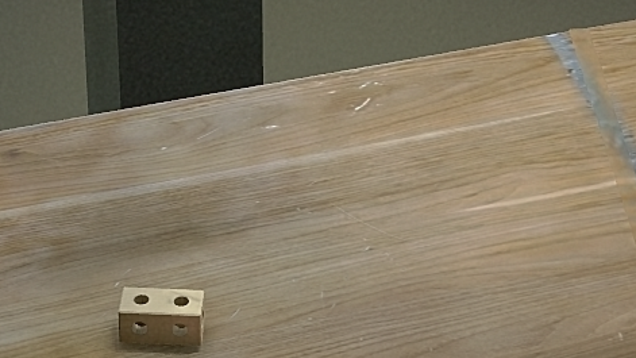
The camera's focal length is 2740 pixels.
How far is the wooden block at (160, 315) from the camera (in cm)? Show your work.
Real size ≈ 6.3 cm
Opposite edges: (119, 314), (205, 318)
Size in pixels = sqrt((205 - 119)^2 + (318 - 314)^2) = 86 px
Depth = focal length * real size / size in pixels = 2740 * 6.3 / 86 = 200.7 cm
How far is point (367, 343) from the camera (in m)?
2.031
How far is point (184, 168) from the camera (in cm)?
221.1
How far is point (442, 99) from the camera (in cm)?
229.8
